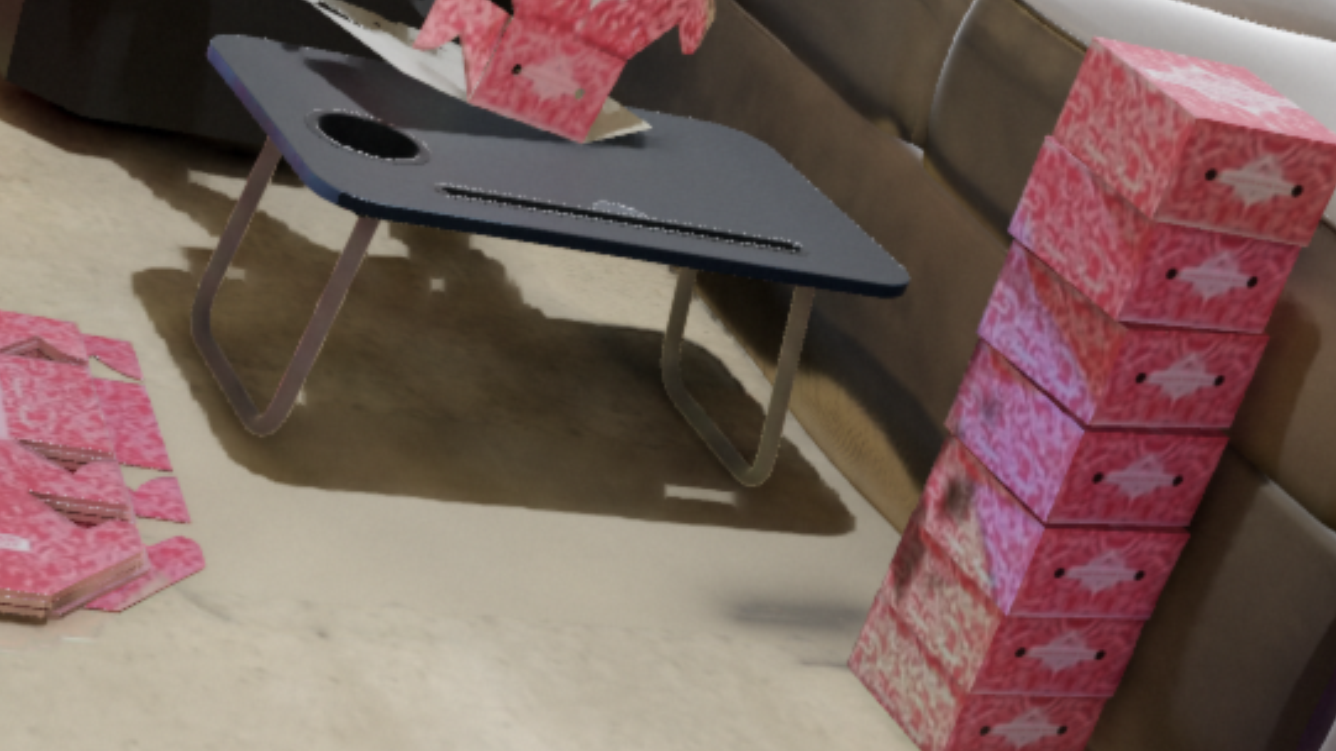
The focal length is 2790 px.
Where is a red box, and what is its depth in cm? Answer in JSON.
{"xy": [1139, 361], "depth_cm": 198.0}
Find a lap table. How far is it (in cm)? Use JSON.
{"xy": [803, 238], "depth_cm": 235.3}
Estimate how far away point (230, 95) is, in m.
2.68
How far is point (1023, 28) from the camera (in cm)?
234.4
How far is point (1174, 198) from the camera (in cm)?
190.7
